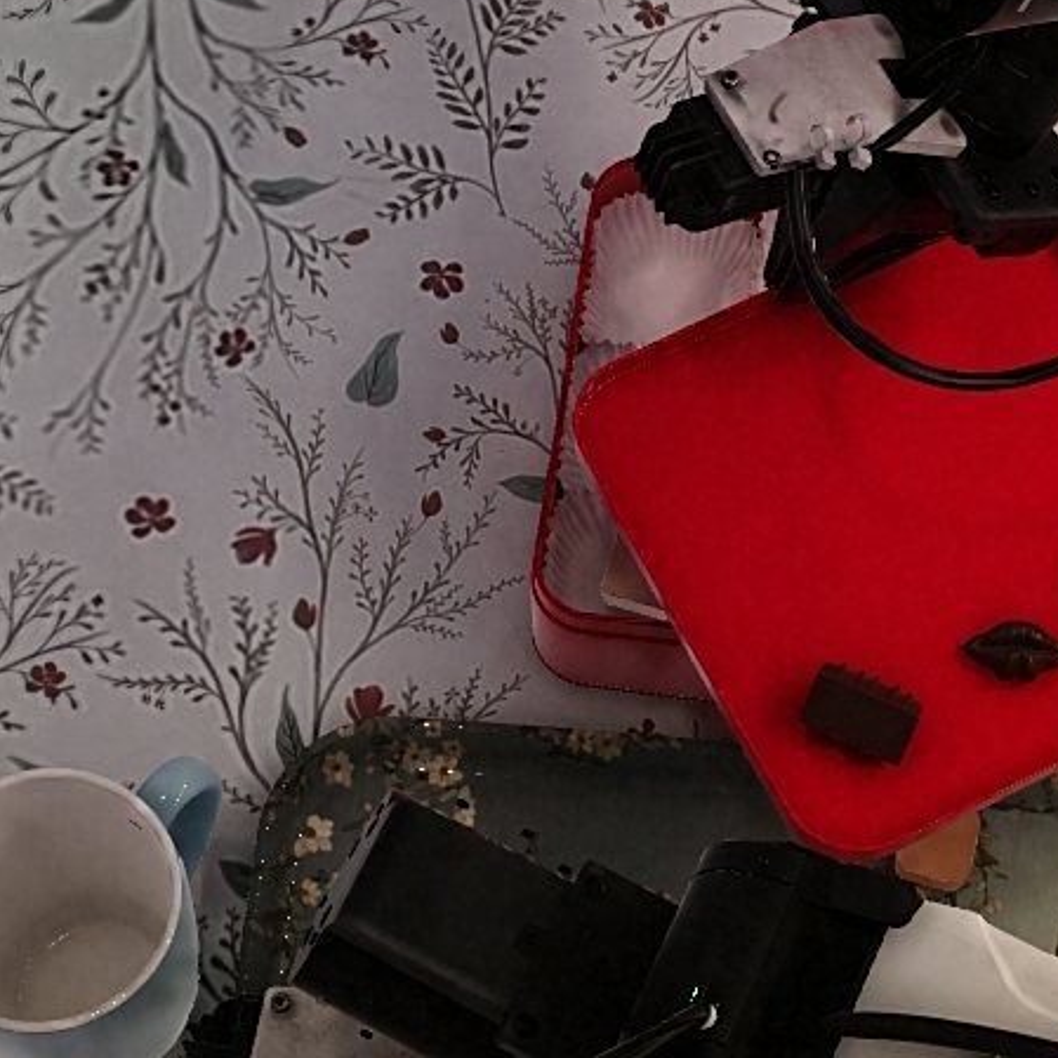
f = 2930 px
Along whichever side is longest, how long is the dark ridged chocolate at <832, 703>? 0.034m.
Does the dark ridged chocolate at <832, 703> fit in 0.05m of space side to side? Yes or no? Yes.
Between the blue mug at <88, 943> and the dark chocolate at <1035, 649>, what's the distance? 0.330m.
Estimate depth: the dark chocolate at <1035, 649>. 0.926m.
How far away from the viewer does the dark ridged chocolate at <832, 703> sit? 0.906m.
